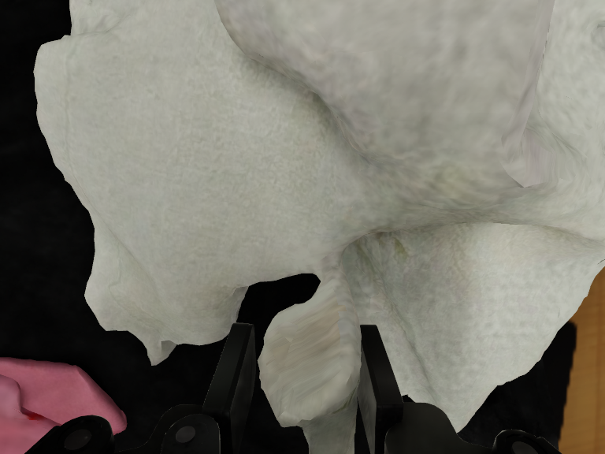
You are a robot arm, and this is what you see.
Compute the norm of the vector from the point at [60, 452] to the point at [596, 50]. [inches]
7.3
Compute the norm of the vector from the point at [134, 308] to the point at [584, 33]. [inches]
7.2
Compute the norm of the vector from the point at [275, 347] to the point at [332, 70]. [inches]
2.7
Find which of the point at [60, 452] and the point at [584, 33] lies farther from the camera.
point at [584, 33]
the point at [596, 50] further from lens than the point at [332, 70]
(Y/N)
Y
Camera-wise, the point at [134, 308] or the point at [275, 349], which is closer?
point at [275, 349]
